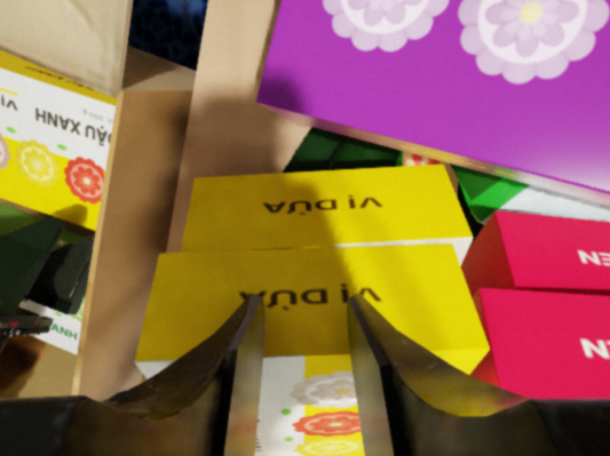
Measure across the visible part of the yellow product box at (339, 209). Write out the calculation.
Real span ~ 13.4 cm
Endpoints: (190, 202), (464, 216)
Apparent span = sqrt((464 - 190)**2 + (216 - 202)**2) = 274 px
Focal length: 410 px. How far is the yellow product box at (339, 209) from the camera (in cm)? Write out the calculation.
Distance from the camera = focal length * real span / apparent span = 410 * 13.4 / 274 = 20.1 cm
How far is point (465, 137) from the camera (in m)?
0.153
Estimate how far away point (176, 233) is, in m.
0.270
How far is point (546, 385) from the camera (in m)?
0.159
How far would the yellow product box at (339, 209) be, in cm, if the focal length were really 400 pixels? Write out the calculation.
Distance from the camera = focal length * real span / apparent span = 400 * 13.4 / 274 = 19.6 cm
